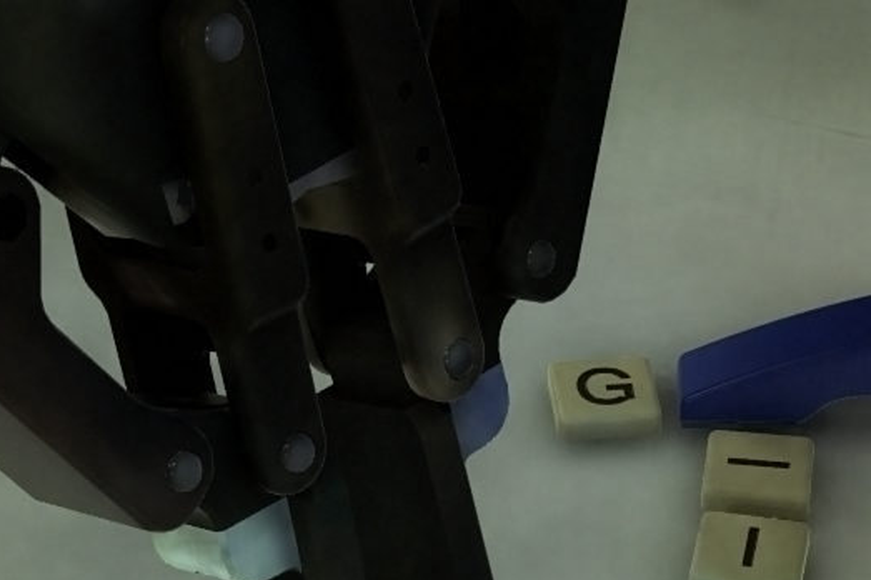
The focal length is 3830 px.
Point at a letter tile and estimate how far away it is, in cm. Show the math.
Location: (783, 470)
Endpoints: (704, 470), (810, 479)
Size in pixels = sqrt((810 - 704)**2 + (479 - 470)**2) = 106 px
Physical size ~ 1.9 cm
Distance = focal length * physical size / size in pixels = 3830 * 1.9 / 106 = 68.7 cm
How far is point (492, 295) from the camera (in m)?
0.519
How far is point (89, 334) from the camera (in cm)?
73.6
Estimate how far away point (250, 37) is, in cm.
47.1
